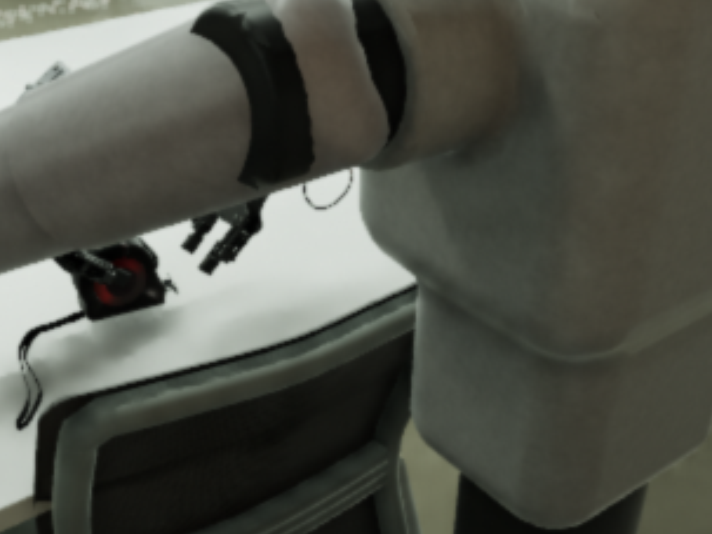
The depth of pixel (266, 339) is 1063 mm.
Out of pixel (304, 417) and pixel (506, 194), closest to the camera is pixel (506, 194).
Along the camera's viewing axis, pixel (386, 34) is 438 mm out.
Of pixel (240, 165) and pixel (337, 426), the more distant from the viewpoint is pixel (337, 426).
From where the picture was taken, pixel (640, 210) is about 482 mm away.
